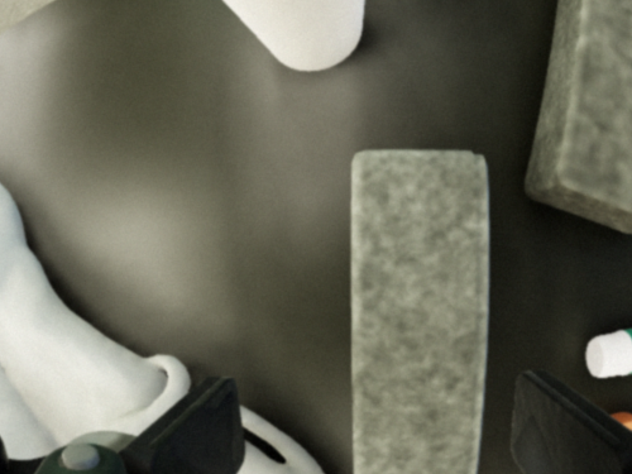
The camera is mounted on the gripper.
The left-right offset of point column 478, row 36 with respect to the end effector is 4.1cm to the right.
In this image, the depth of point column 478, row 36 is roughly 14.1cm.
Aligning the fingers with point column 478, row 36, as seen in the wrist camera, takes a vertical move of 12.0cm up.
